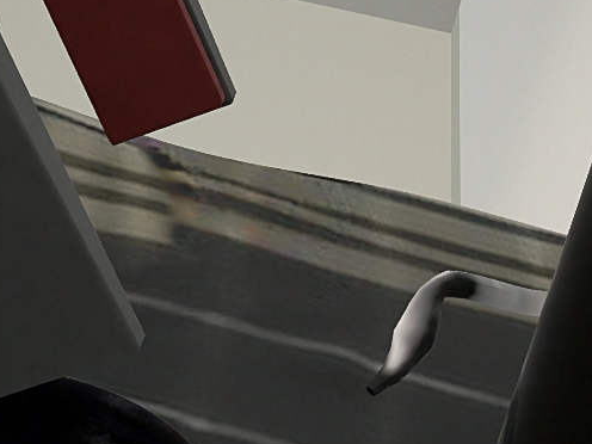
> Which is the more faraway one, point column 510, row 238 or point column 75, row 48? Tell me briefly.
Probably point column 510, row 238.
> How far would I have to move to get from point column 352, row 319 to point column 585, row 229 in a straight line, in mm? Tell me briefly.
About 113 mm apart.
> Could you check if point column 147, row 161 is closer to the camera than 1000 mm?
Yes.
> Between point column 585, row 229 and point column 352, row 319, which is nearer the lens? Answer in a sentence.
Point column 585, row 229 is closer to the camera.
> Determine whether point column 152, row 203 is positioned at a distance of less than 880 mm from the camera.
Yes.
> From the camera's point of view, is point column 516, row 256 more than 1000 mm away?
No.
